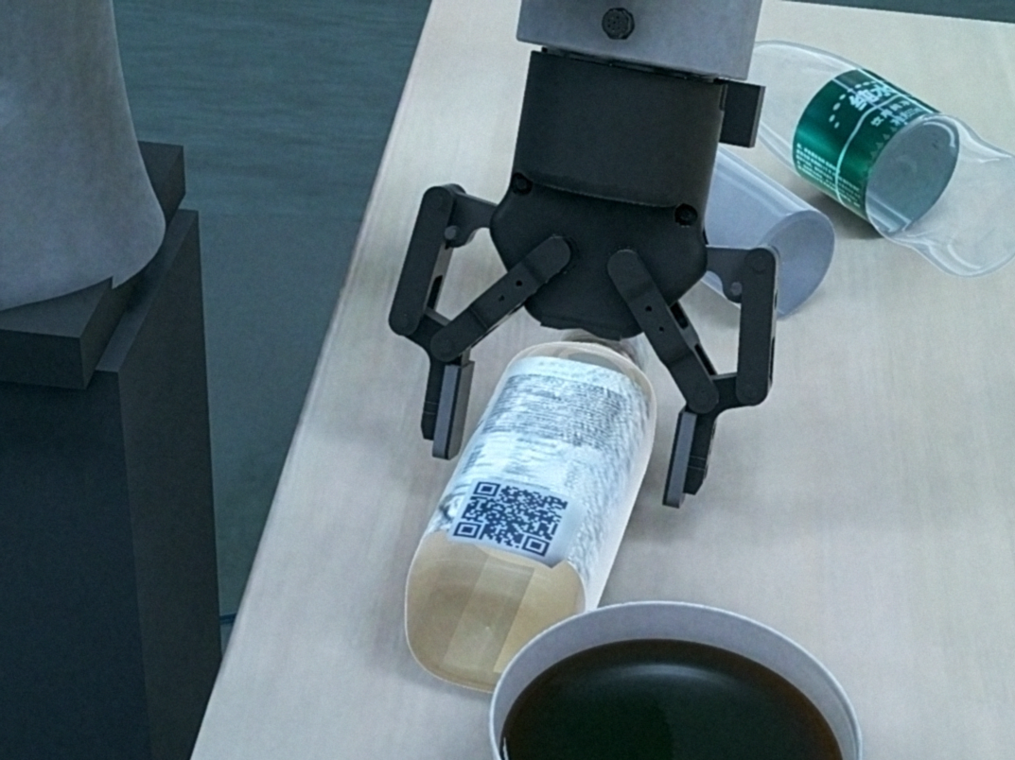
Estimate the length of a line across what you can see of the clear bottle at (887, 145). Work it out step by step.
True span ≈ 6.2 cm
Endpoints: (851, 209), (916, 98)
Span in pixels = sqrt((916 - 851)^2 + (209 - 98)^2) = 129 px
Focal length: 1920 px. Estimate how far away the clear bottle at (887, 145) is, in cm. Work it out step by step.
Depth = focal length * true span / span in pixels = 1920 * 6.2 / 129 = 92.3 cm
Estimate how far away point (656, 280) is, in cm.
71.7
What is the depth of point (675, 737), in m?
0.607
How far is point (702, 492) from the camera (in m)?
0.781
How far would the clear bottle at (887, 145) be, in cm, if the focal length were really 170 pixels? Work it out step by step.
Depth = focal length * true span / span in pixels = 170 * 6.2 / 129 = 8.2 cm
